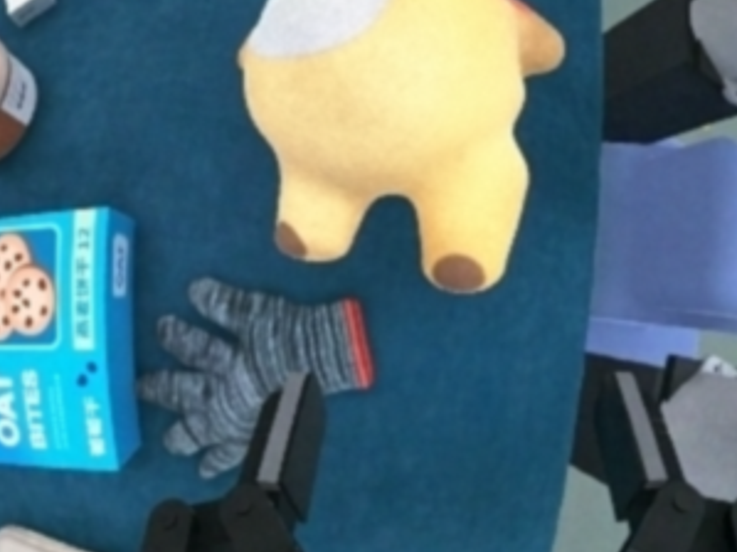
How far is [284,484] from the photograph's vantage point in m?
0.099

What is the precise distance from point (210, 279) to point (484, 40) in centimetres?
24.1

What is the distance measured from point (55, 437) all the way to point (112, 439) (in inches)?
1.71

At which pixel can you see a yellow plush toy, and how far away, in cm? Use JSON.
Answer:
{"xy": [395, 62], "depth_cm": 14.3}

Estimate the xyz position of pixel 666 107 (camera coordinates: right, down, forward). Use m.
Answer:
(0.400, -0.250, 0.528)

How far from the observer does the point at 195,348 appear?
0.309 metres

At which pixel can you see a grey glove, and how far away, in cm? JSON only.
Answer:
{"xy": [240, 390], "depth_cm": 31.1}

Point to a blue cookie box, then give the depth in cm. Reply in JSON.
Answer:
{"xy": [13, 277], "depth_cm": 24.6}

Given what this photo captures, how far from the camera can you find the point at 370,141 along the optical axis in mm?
164

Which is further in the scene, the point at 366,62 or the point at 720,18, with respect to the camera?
the point at 720,18

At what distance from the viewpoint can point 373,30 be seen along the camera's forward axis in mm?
139

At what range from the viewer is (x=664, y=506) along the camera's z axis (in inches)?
3.00

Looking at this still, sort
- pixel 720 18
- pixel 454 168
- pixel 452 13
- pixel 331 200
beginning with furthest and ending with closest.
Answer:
pixel 720 18 → pixel 331 200 → pixel 454 168 → pixel 452 13

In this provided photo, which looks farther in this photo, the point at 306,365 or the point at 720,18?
the point at 720,18

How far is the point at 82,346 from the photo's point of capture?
25.4 centimetres

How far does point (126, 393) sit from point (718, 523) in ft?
1.082

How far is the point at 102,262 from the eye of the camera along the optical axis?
258mm

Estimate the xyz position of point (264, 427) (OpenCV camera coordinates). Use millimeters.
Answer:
(-28, 39, 117)

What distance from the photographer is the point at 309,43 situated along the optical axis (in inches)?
5.74

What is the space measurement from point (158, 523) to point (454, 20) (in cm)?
16.8
